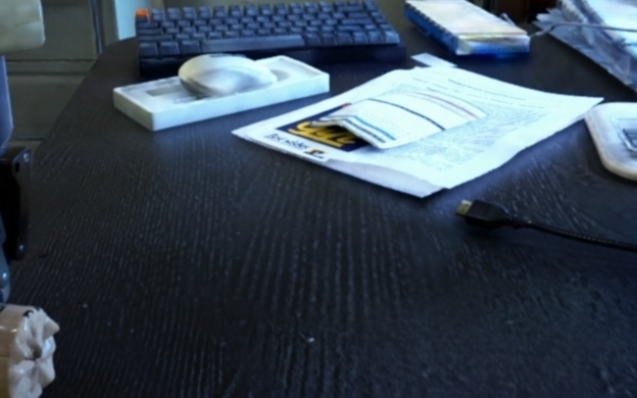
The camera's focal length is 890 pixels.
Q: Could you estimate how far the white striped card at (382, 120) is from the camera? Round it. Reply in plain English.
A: About 82 cm.
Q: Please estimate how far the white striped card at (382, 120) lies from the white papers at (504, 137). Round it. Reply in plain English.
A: About 11 cm, straight-line.
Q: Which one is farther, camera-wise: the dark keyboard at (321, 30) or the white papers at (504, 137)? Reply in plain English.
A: the dark keyboard
